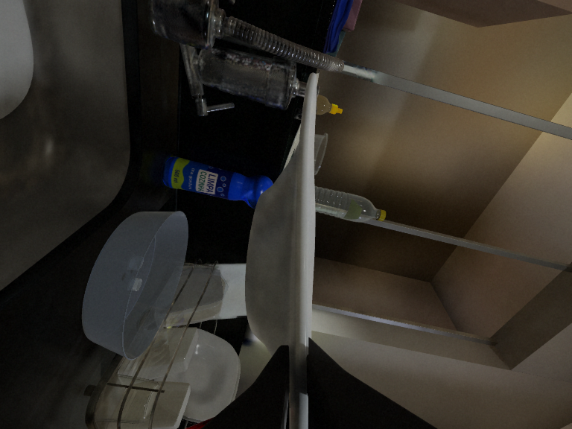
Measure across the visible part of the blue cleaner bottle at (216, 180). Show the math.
Real size: about 6.1 cm
Opposite edges: (213, 196), (220, 168)
Apparent size = sqrt((220 - 213)^2 + (196 - 168)^2) = 29 px
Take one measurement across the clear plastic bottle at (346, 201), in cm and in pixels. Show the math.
Real size: about 7.0 cm
Opposite edges: (343, 219), (349, 192)
Apparent size = sqrt((349 - 343)^2 + (219 - 192)^2) = 28 px
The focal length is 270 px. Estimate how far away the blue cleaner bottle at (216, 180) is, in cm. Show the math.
Distance from the camera = focal length * real size / apparent size = 270 * 6.1 / 29 = 56.8 cm
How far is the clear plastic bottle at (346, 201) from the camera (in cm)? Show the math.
Distance from the camera = focal length * real size / apparent size = 270 * 7.0 / 28 = 67.5 cm
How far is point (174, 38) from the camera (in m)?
0.237
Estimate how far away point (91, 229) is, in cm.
37.1
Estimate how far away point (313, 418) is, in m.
0.072
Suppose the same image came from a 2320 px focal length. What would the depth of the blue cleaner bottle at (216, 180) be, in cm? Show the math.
Distance from the camera = focal length * real size / apparent size = 2320 * 6.1 / 29 = 488.0 cm
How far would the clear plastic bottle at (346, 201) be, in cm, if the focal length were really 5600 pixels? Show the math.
Distance from the camera = focal length * real size / apparent size = 5600 * 7.0 / 28 = 1400.0 cm
